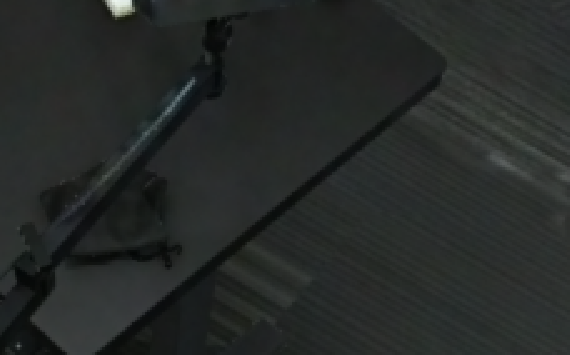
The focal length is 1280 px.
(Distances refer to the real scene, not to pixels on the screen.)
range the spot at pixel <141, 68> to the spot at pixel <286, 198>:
0.24 m.
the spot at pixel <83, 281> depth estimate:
1.33 m.
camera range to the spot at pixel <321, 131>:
1.48 m.
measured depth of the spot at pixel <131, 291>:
1.33 m.
